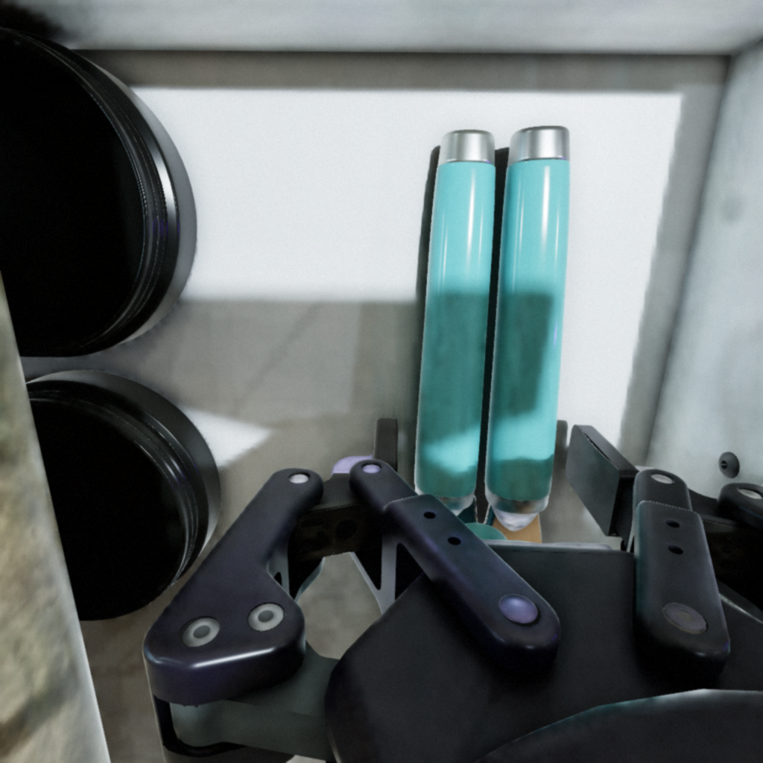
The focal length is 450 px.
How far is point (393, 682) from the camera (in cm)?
6.5
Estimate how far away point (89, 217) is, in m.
0.155
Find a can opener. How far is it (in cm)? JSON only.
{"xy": [527, 434], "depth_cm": 14.9}
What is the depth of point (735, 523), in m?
0.110
